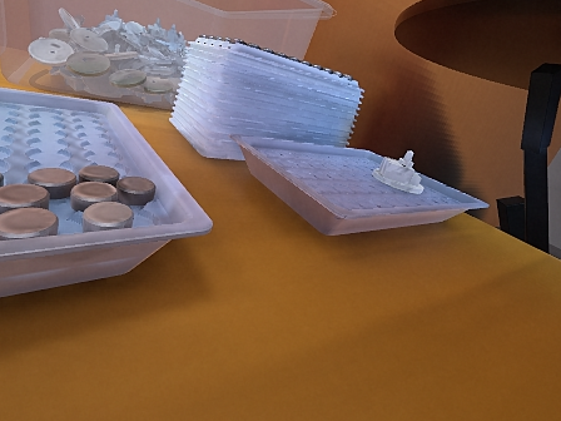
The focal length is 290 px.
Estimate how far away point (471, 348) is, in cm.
8.9
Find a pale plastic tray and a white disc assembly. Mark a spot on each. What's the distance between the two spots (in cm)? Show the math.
Pale plastic tray: at (346, 181), depth ≈ 17.4 cm
White disc assembly: at (388, 171), depth ≈ 18.6 cm
Offset in the image plane ≈ 3.2 cm
Depth offset = 18.6 − 17.4 = 1.2 cm
Distance = √(offset in the image plane² + depth offset²) = √(3.2² + 1.2²) = 3.4 cm
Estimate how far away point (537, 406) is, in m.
0.076
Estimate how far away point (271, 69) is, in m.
0.197
